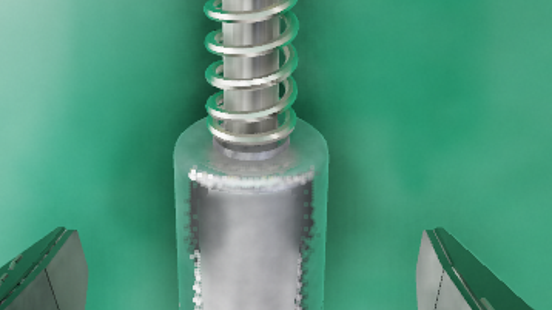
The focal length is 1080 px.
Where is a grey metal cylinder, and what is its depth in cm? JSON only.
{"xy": [245, 195], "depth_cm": 13.7}
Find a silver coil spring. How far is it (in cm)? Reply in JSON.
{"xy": [216, 5], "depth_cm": 13.8}
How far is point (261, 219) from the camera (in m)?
0.138
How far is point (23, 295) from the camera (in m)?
0.120
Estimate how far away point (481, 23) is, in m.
0.147
